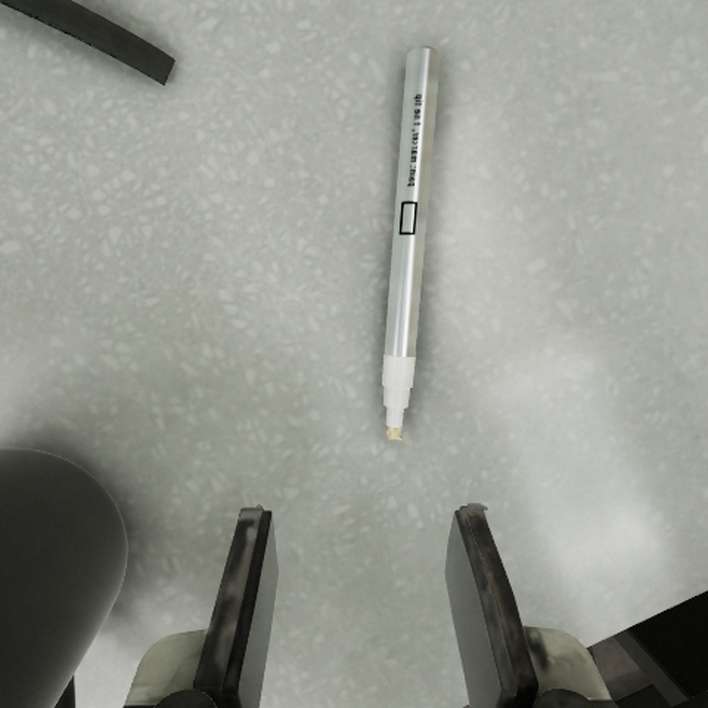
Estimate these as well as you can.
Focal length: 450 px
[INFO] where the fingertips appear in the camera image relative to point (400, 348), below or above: Below.
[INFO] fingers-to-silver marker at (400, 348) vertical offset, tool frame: Up: 0.022m.
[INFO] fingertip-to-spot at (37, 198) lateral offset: Left: 0.109m.
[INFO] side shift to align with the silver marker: Right: 0.015m.
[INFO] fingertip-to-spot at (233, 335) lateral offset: Left: 0.043m.
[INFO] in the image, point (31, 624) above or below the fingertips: Below.
